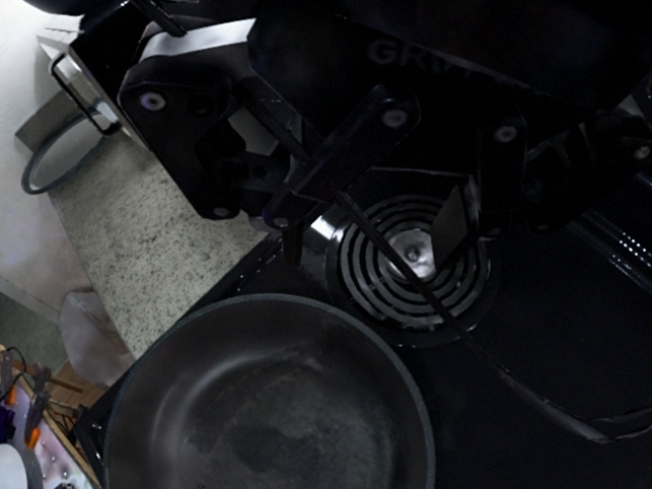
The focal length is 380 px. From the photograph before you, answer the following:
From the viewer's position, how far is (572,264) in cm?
34.1

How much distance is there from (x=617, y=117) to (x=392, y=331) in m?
0.283

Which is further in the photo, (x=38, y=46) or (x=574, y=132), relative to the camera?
(x=38, y=46)

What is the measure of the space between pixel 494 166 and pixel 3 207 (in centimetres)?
122.7

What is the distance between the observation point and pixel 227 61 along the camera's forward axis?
0.073m

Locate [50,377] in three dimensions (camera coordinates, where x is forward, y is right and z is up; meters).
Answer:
(0.626, -0.584, -0.273)

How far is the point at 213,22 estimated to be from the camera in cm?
7.9

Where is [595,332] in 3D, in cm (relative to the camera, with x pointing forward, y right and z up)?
(30.0, 26.3, -7.4)

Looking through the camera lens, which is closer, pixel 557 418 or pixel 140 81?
pixel 140 81

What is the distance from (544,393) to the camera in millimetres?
284

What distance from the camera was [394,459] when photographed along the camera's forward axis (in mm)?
260

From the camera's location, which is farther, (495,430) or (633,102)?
(495,430)

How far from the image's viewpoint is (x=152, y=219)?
566mm

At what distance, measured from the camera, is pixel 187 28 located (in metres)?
0.075

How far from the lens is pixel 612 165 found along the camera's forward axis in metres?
0.087

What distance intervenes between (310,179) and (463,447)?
11.24 inches

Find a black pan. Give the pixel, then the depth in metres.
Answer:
[283, 461], 0.280 metres

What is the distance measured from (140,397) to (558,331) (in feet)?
1.285
